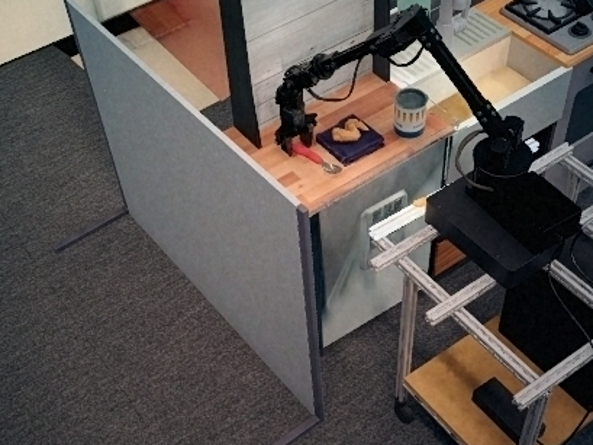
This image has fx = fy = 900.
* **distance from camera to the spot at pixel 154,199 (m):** 2.14
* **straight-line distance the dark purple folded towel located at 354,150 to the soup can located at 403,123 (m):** 0.11
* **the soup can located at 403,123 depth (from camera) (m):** 1.77
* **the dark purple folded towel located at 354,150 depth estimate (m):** 1.76
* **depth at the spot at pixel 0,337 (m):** 2.15
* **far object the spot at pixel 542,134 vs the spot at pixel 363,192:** spot at pixel 542,134
